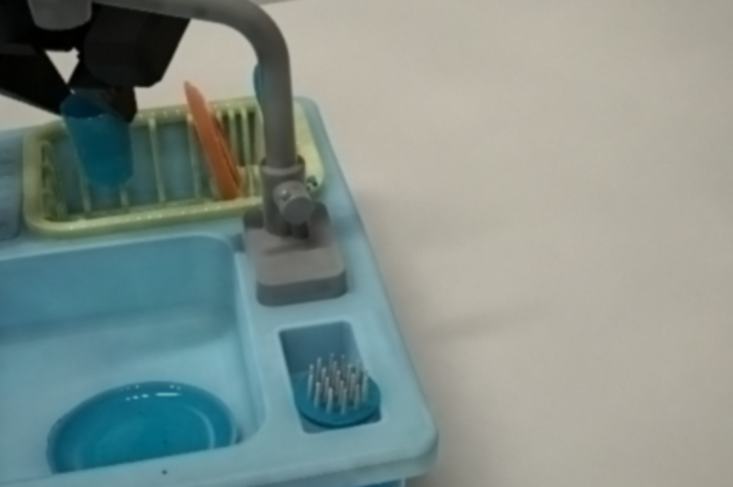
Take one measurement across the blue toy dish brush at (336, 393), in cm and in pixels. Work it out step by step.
Physical size ≈ 3.9 cm
Edges: (309, 366), (365, 422)
Size in the image = √((365 - 309)² + (422 - 366)²) = 79 px
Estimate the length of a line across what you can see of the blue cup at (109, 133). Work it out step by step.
Physical size ≈ 3.6 cm
Edges: (73, 147), (130, 126)
Size in the image = √((130 - 73)² + (147 - 126)²) = 61 px
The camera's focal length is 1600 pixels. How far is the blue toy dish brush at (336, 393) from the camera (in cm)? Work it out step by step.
Depth = focal length · physical size / size in the image = 1600 · 3.9 / 79 = 79.0 cm
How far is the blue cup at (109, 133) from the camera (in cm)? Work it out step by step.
Depth = focal length · physical size / size in the image = 1600 · 3.6 / 61 = 94.4 cm
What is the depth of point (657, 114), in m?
1.266
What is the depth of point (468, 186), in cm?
117.3
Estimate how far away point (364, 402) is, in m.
0.789
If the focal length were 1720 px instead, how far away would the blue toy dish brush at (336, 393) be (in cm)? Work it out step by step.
Depth = focal length · physical size / size in the image = 1720 · 3.9 / 79 = 84.9 cm
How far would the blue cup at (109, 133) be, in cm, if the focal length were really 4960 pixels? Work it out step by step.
Depth = focal length · physical size / size in the image = 4960 · 3.6 / 61 = 292.7 cm
